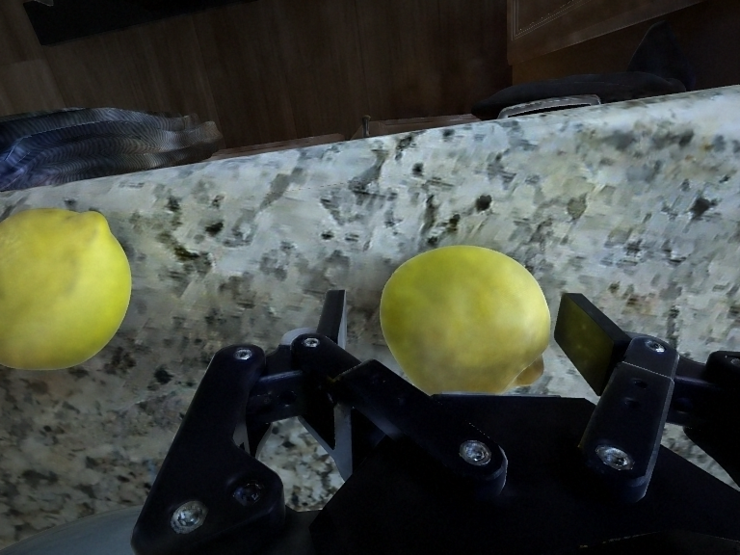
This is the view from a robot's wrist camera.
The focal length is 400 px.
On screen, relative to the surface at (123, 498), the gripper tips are higher.
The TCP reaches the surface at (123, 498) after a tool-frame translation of 18.8 centimetres left, 14.8 centimetres down and 1.6 centimetres forward.
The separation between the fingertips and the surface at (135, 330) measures 15.5 centimetres.
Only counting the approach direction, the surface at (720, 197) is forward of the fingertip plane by 1.6 centimetres.
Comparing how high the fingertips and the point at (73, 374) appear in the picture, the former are higher.
